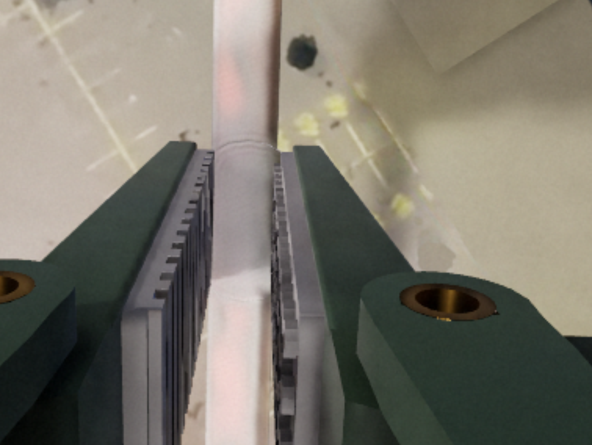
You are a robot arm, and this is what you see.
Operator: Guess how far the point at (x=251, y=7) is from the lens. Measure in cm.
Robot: 11.9 cm
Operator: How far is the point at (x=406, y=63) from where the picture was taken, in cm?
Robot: 22.9 cm
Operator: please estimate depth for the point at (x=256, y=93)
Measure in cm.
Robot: 12.1 cm
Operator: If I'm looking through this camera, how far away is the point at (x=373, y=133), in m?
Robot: 0.230 m
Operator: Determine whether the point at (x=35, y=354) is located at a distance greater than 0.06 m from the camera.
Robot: No
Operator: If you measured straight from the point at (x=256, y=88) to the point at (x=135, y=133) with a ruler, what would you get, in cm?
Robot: 11.5 cm
